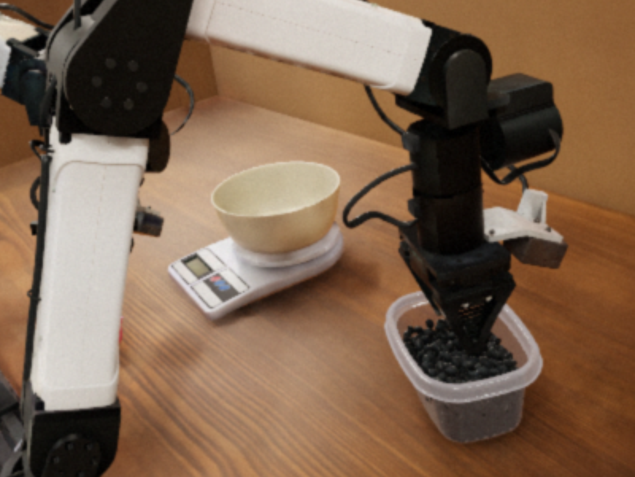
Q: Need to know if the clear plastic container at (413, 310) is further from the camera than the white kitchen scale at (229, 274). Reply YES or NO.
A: NO.
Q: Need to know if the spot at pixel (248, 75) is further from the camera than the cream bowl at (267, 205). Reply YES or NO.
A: YES.
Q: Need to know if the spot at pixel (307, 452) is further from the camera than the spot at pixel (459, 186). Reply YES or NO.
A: YES.
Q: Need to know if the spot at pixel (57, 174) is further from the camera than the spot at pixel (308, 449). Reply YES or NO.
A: NO.
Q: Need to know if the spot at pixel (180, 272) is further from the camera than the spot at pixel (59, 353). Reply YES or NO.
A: YES.
